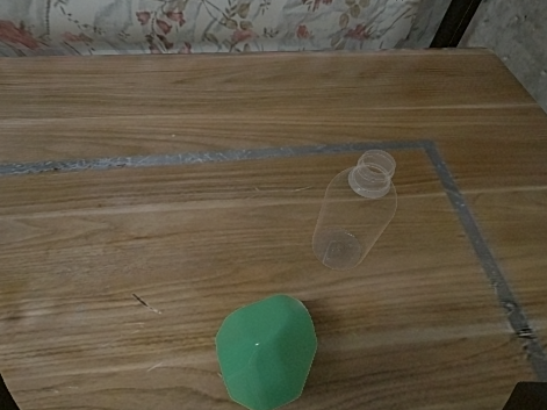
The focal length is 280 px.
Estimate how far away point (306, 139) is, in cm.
41.2
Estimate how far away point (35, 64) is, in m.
0.482
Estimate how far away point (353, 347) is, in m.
0.271
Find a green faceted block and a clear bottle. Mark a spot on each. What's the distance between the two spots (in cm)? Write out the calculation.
Green faceted block: pixel (254, 333), depth ≈ 19.0 cm
Clear bottle: pixel (336, 238), depth ≈ 25.3 cm
Gap in the image plane ≈ 9.1 cm
Depth gap = 25.3 − 19.0 = 6.3 cm
Distance = √(gap in the image plane² + depth gap²) = √(9.1² + 6.3²) = 11.1 cm
